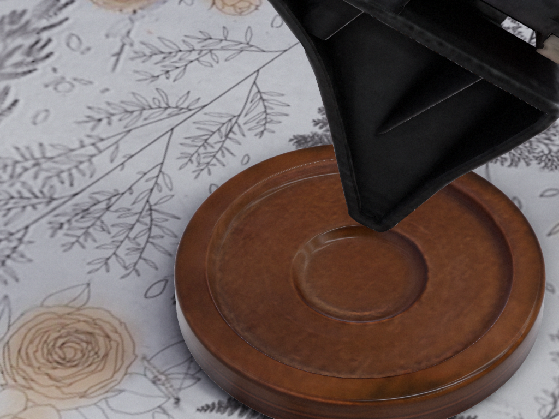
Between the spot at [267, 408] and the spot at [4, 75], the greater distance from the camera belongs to the spot at [4, 75].
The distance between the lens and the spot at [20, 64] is 701 mm.
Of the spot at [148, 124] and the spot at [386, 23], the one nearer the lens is the spot at [386, 23].
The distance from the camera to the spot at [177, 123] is 677 mm.
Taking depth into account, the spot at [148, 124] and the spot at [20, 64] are 56 mm apart.
